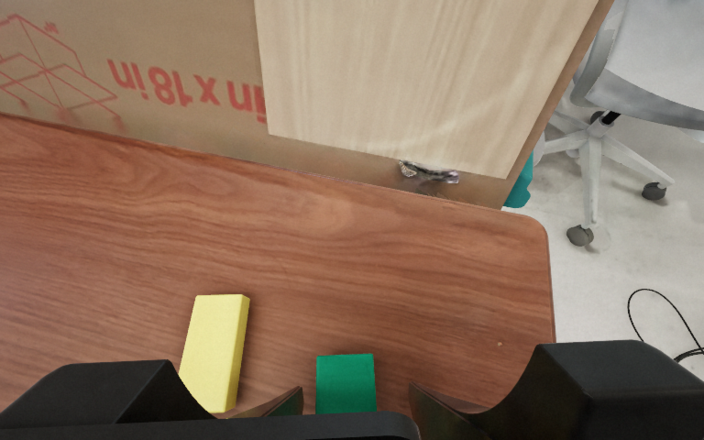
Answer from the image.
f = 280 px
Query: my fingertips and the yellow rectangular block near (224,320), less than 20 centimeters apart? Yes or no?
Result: yes
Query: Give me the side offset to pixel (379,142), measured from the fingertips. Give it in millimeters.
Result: 25 to the right
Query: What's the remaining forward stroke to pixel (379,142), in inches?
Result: 5.6
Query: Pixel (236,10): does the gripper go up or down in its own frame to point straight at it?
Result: up
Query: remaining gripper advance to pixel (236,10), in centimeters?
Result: 14.4
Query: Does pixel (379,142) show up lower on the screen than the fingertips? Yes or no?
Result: no
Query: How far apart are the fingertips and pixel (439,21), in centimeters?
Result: 22.8
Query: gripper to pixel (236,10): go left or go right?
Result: left
